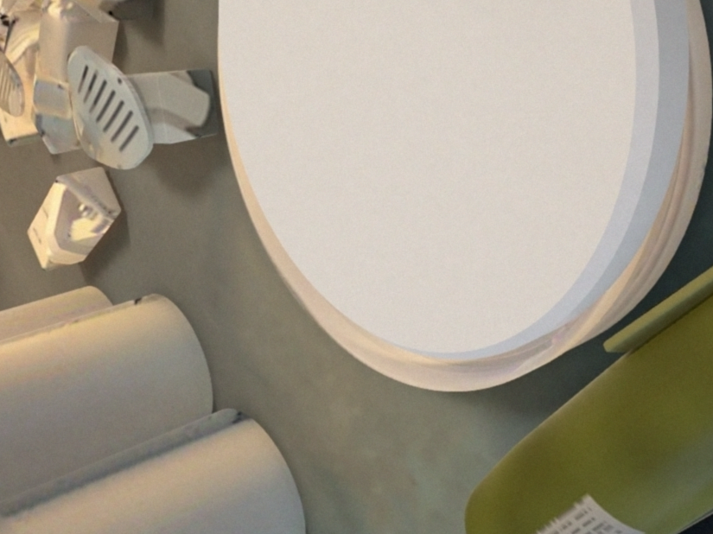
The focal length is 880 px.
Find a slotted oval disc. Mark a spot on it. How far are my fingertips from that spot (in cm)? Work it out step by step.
Where the fingertips would meet: at (349, 322), depth ≈ 9.5 cm
Slotted oval disc: at (119, 110), depth ≈ 39.8 cm
Forward = object depth - fingertip depth = 39.8 - 9.5 = 30.3 cm
Right of the fingertips ≈ -10.0 cm
Down from the fingertips ≈ -8.2 cm
Distance = sqrt(forward^2 + right^2 + down^2) = sqrt(30.3^2 + (-10.0)^2 + (-8.2)^2) = 32.9 cm
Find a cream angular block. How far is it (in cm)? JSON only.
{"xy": [67, 234], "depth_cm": 50.2}
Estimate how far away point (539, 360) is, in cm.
25.0
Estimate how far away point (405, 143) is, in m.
0.246
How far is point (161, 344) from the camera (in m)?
0.463
